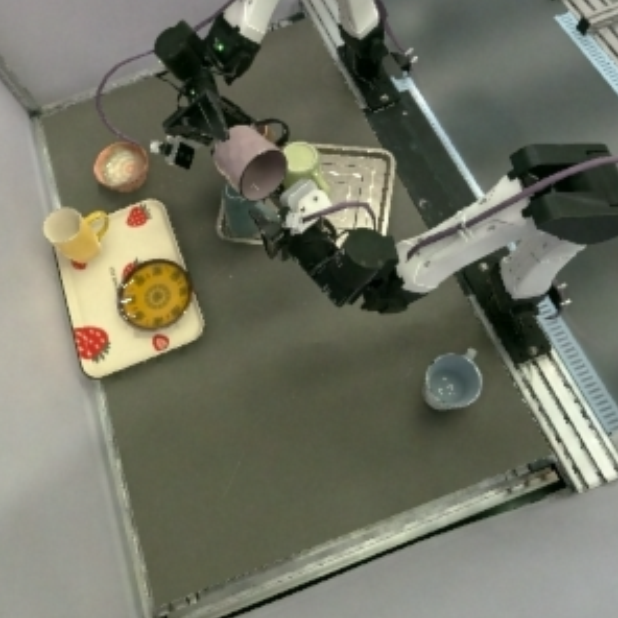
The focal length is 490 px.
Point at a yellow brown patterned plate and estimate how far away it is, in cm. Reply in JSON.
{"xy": [168, 291], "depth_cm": 98.3}
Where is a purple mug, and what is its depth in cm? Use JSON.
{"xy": [245, 151], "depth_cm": 72.0}
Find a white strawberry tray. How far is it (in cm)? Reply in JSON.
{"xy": [126, 243], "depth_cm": 104.0}
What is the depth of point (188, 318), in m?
0.964
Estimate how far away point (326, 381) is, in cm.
89.6
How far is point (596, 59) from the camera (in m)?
1.062
